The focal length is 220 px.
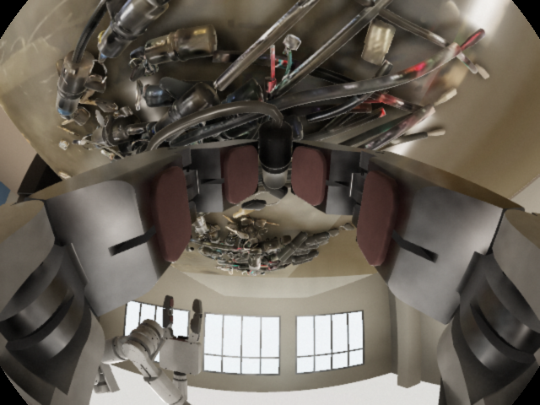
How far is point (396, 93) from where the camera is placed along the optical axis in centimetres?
15.6

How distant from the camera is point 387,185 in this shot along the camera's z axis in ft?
0.182

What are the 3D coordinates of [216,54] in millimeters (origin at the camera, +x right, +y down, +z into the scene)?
(-36, -99, 119)

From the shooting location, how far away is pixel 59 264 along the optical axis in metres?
0.028

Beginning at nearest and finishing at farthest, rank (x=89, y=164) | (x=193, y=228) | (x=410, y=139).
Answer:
1. (x=410, y=139)
2. (x=89, y=164)
3. (x=193, y=228)

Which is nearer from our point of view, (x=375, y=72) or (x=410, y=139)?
(x=375, y=72)

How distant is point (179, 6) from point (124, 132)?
0.122 metres

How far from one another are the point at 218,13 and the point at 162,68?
0.218 feet

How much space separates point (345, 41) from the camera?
0.103m

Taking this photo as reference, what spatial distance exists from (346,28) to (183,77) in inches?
5.12

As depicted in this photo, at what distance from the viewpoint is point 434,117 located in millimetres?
172

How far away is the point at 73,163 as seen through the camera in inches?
9.26

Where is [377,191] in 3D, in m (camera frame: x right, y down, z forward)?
(0.034, -0.003, 0.062)

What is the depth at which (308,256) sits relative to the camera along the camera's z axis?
555 millimetres

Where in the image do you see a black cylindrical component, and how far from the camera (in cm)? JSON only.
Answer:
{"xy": [275, 159], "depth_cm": 13.4}

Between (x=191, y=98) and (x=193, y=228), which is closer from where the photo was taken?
(x=191, y=98)

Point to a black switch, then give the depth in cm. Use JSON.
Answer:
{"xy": [69, 80], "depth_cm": 10.4}

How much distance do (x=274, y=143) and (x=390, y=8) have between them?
13.3 centimetres

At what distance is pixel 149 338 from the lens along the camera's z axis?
0.494 m
